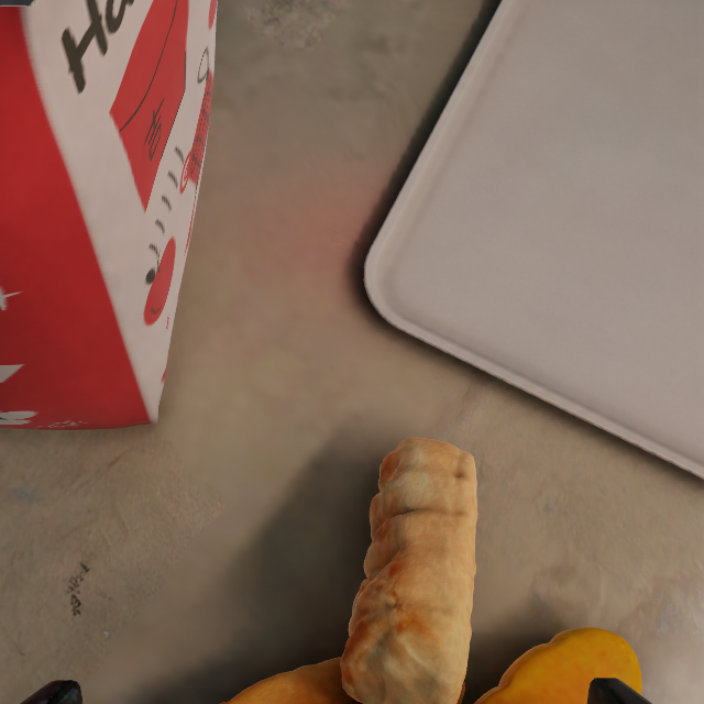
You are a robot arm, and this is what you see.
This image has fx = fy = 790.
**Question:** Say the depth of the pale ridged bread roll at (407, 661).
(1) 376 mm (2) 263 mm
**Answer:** 2

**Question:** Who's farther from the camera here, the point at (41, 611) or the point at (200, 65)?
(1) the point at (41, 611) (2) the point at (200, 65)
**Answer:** 1

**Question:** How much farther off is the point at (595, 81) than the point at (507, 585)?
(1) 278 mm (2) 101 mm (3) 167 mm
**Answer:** 2

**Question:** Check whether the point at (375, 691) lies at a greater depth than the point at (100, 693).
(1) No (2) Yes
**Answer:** 1

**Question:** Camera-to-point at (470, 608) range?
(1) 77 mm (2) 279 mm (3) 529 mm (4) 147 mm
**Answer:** 2

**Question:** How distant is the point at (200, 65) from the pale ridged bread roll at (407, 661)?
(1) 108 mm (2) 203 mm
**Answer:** 2

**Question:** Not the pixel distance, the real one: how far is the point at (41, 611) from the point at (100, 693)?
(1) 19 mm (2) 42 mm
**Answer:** 2

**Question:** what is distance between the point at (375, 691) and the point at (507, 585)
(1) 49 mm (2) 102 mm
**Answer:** 2

